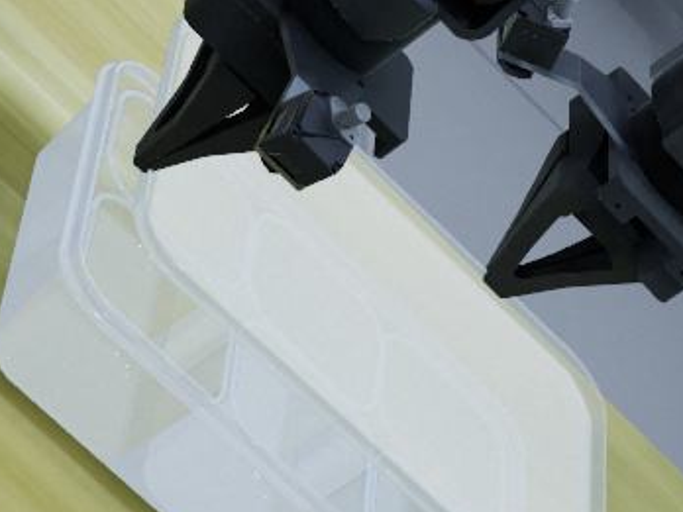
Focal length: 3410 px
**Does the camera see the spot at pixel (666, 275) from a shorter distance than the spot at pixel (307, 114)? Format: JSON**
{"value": false}

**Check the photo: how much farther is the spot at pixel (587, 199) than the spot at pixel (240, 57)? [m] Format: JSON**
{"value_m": 0.20}

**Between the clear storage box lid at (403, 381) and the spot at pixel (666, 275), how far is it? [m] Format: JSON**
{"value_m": 0.14}

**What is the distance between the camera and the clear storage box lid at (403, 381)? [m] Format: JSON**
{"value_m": 1.45}

